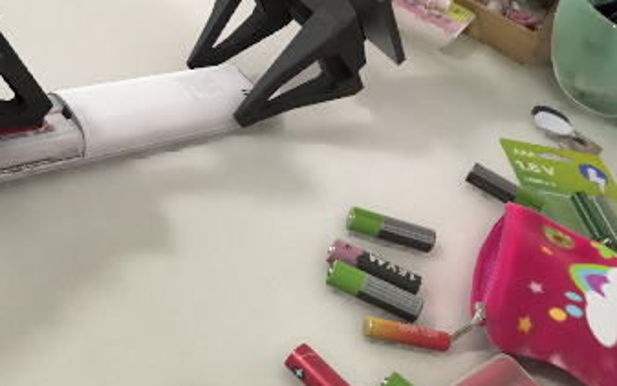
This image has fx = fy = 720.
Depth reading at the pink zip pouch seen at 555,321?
14.6 inches

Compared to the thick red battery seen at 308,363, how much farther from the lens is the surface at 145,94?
3.5 inches

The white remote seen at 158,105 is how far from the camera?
15.7 inches

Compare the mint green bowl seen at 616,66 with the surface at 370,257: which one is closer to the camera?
The surface at 370,257

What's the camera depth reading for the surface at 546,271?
15.3 inches

